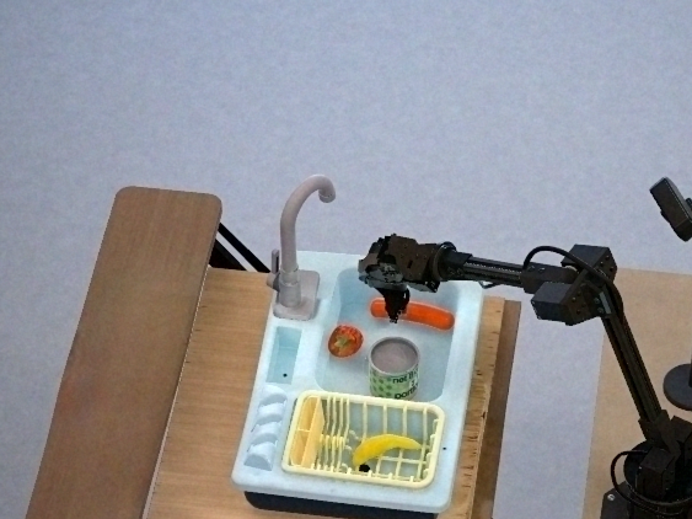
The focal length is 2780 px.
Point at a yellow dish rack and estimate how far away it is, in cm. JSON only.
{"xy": [311, 405], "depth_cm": 336.7}
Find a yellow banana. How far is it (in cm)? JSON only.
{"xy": [380, 442], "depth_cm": 334.8}
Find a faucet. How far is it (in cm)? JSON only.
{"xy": [309, 282], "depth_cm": 348.8}
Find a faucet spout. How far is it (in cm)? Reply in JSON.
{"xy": [287, 283], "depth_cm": 343.0}
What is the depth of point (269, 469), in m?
3.29
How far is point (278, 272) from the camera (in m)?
3.45
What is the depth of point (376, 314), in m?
3.52
